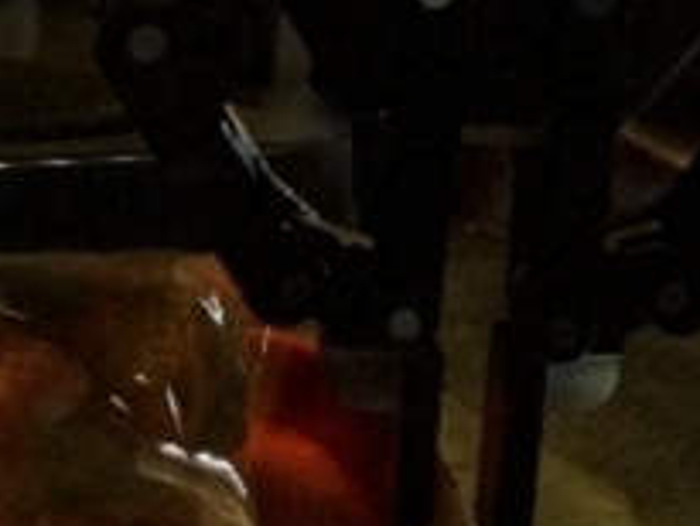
> Give me the depth of the spot at pixel (158, 145). Measure in inches. A rough figure will do.
The spot at pixel (158, 145) lies at roughly 20 in from the camera.
> Please give distance of the spot at pixel (551, 247) from the spot at pixel (244, 268). Measure in inches. A rough figure will do.
A string stretched from the spot at pixel (551, 247) to the spot at pixel (244, 268) would measure 2 in.
> How much distance separates the camera from the spot at pixel (558, 80), in inches? A rough figure will do.
Seen from the camera, the spot at pixel (558, 80) lies at a depth of 20 in.
> How far into the scene is the spot at pixel (155, 63), counting from the camera, in inches? A rough figure will do.
The camera is separated from the spot at pixel (155, 63) by 20 in.
